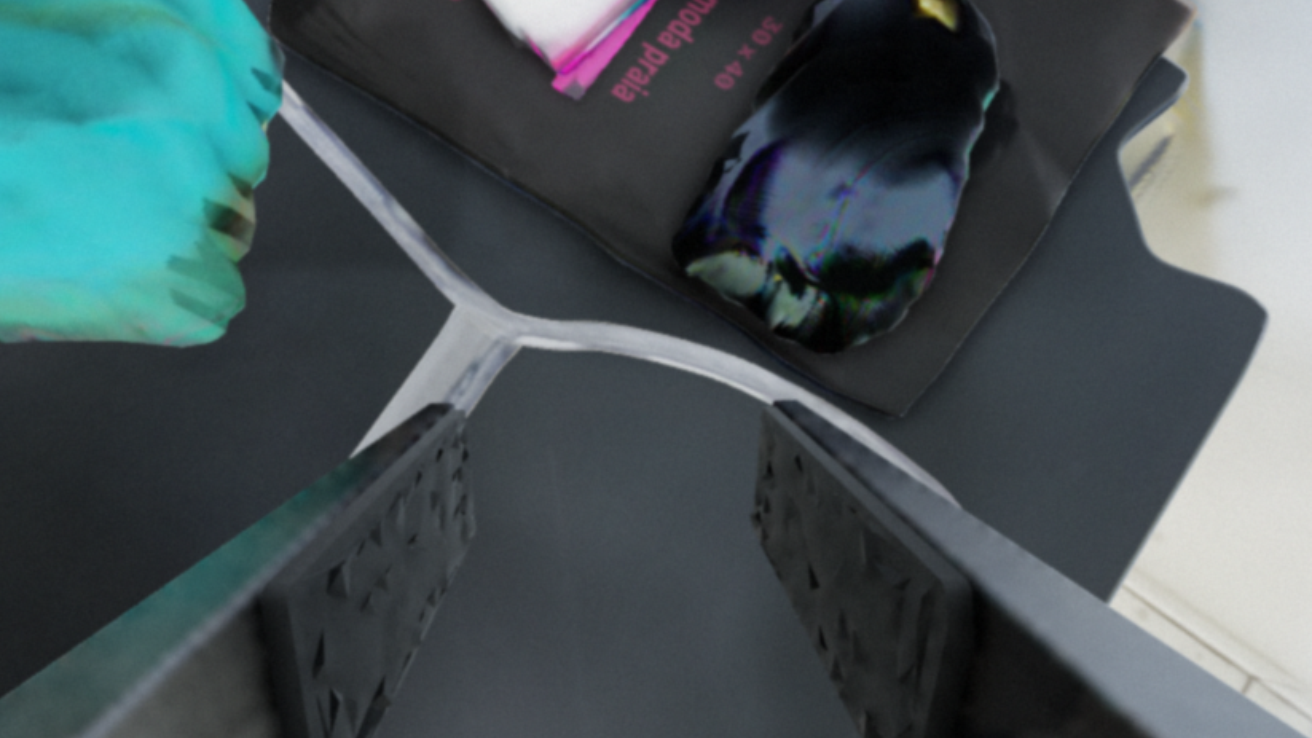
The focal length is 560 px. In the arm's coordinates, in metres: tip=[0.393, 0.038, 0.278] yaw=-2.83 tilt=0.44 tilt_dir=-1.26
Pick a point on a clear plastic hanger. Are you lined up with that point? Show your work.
Clear plastic hanger: at (471, 362)
Spot straight below the gripper: (613, 494)
Gap right in the picture: about -0.070 m
Gap up in the picture: about 0.066 m
Picture right, in the arm's axes = (cos(yaw), sin(yaw)) = (cos(-2.83), sin(-2.83)) = (-0.952, -0.307)
Picture up, in the arm's axes = (-sin(yaw), cos(yaw)) = (0.307, -0.952)
Move = gap right * picture right + gap up * picture up = -0.070 * (-0.952, -0.307) + 0.066 * (0.307, -0.952) = (0.087, -0.041) m
New position = tip + move = (0.393, 0.038) + (0.087, -0.041) = (0.480, -0.003) m
Distance to move = sqrt(0.087^2 + (-0.041)^2) = 0.096 m
Lined up (within 0.02 m)? 0.096 >= 0.02, so no
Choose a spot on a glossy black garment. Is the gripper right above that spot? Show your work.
Glossy black garment: at (826, 274)
Spot straight below the gripper: (613, 494)
Gap right in the picture: about 0.100 m
Gap up in the picture: about 0.100 m
Picture right, in the arm's axes = (cos(yaw), sin(yaw)) = (cos(-2.83), sin(-2.83)) = (-0.952, -0.307)
Picture up, in the arm's axes = (-sin(yaw), cos(yaw)) = (0.307, -0.952)
Move = gap right * picture right + gap up * picture up = 0.100 * (-0.952, -0.307) + 0.100 * (0.307, -0.952) = (-0.065, -0.126) m
New position = tip + move = (0.393, 0.038) + (-0.065, -0.126) = (0.328, -0.088) m
Distance to move = sqrt((-0.065)^2 + (-0.126)^2) = 0.142 m
Lined up (within 0.02 m)? 0.142 >= 0.02, so no
